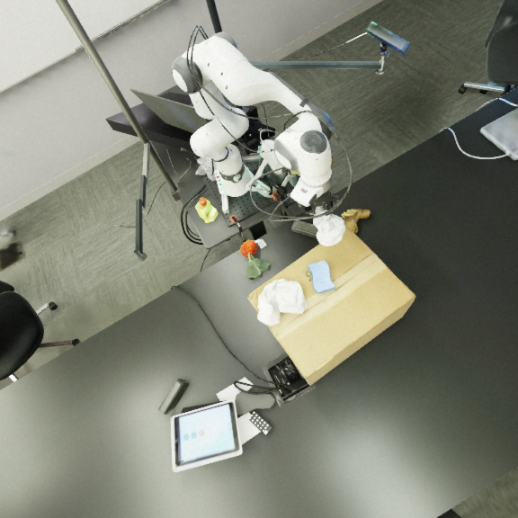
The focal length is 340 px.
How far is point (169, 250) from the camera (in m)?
2.602
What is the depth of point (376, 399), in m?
1.252
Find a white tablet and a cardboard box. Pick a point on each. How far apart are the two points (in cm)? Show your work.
White tablet: pixel (194, 428), depth ≈ 128.8 cm
Cardboard box: pixel (370, 281), depth ≈ 116.6 cm
Gap in the image plane ≈ 84.8 cm
Depth gap = 128.8 - 116.6 = 12.2 cm
Straight-line distance = √(gap in the image plane² + depth gap²) = √(84.8² + 12.2²) = 85.7 cm
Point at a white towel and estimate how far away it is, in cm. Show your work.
Location: (291, 290)
Edge pixels: (259, 309), (302, 291)
Span in the image = √((302 - 259)² + (309 - 291)²) = 47 px
Actual span ≈ 16.5 cm
Depth = focal length · actual span / span in the image = 340 · 16.5 / 47 = 119.4 cm
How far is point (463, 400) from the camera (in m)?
1.194
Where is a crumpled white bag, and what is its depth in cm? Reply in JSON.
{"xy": [330, 227], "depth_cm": 105.6}
